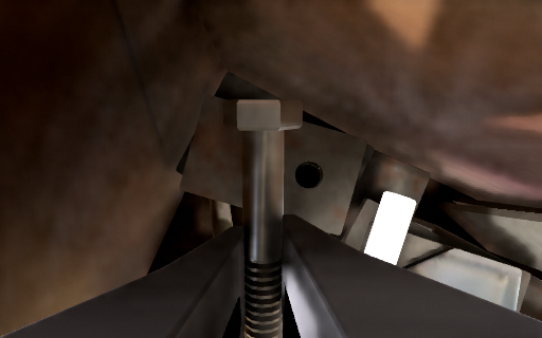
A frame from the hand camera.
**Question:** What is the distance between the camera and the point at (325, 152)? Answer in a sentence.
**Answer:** The distance between the lens and the point at (325, 152) is 127 mm.

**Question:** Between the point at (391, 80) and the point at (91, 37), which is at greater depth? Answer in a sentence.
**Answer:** Ranking the point at (391, 80) and the point at (91, 37) by depth, the farther comes out as the point at (391, 80).

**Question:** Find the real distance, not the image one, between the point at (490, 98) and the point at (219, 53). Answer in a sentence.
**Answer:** Between the point at (490, 98) and the point at (219, 53), the distance is 88 mm.

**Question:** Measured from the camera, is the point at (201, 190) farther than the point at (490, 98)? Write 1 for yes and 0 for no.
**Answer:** 1

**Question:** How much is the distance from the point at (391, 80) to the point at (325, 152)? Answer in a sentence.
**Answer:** The segment joining the point at (391, 80) and the point at (325, 152) has a length of 48 mm.

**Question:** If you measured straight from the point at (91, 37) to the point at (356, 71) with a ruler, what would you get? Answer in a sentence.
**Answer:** The actual distance between the point at (91, 37) and the point at (356, 71) is close to 52 mm.

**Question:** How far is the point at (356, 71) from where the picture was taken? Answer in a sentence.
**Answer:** From the viewpoint of this photo, the point at (356, 71) is 86 mm away.

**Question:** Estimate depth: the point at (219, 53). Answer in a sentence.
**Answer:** The range from the camera to the point at (219, 53) is 131 mm.

